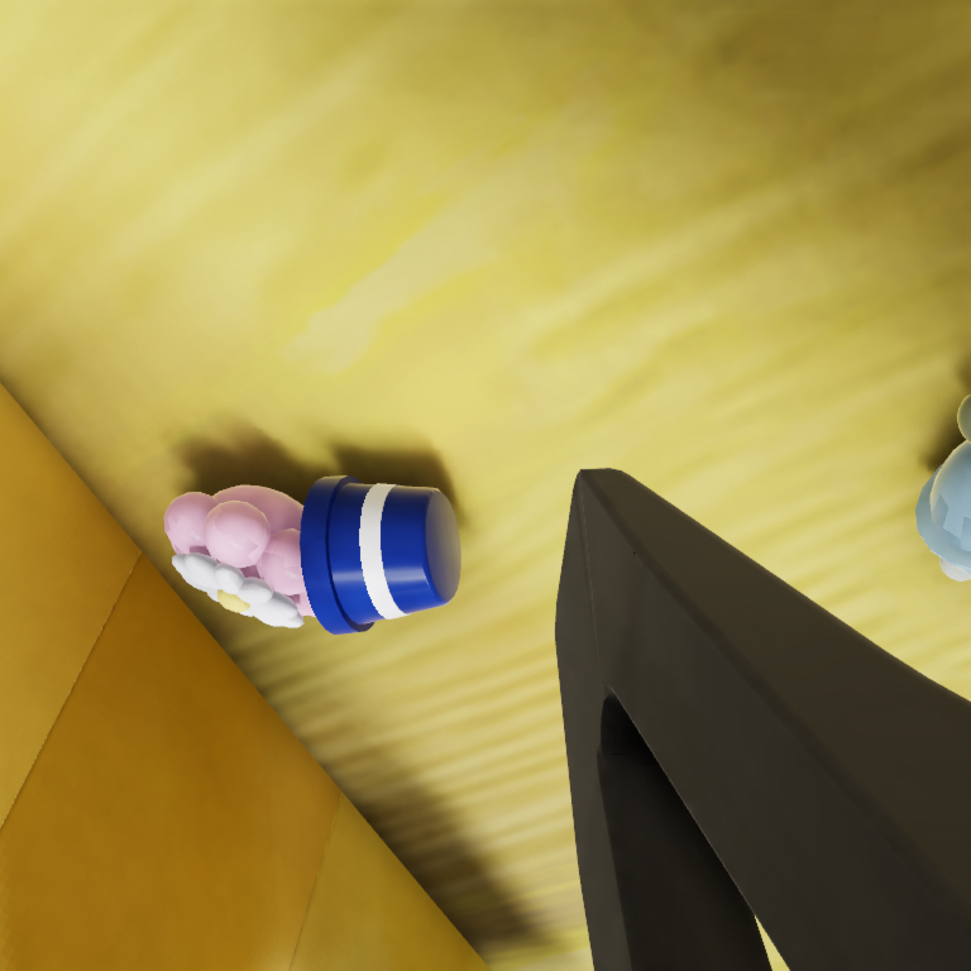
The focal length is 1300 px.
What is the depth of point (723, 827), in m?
0.06
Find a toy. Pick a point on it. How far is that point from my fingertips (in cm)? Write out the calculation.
Where the fingertips would meet: at (209, 562), depth ≈ 8.8 cm
Toy: at (406, 546), depth ≈ 17.6 cm
Ahead = object depth - fingertip depth = 17.6 - 8.8 = 8.8 cm
Right of the fingertips ≈ 1.9 cm
Down from the fingertips ≈ 0.3 cm
Distance = sqrt(ahead^2 + right^2 + down^2) = sqrt(8.8^2 + 1.9^2 + 0.3^2) = 9.0 cm
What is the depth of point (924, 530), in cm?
15.8
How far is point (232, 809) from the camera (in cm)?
22.1
